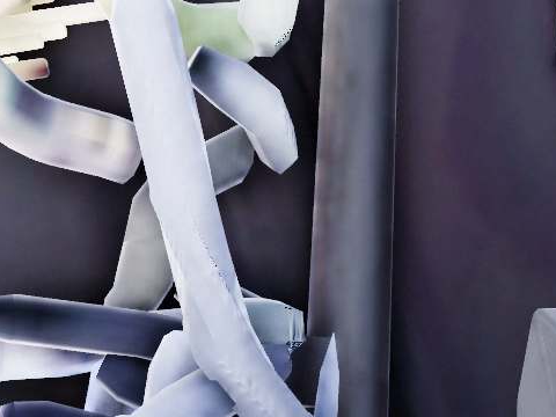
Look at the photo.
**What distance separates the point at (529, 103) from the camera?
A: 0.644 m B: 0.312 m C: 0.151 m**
C: 0.151 m

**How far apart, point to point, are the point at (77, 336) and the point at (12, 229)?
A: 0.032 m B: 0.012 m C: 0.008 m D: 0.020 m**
A: 0.032 m

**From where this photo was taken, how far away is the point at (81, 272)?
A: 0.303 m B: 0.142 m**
B: 0.142 m

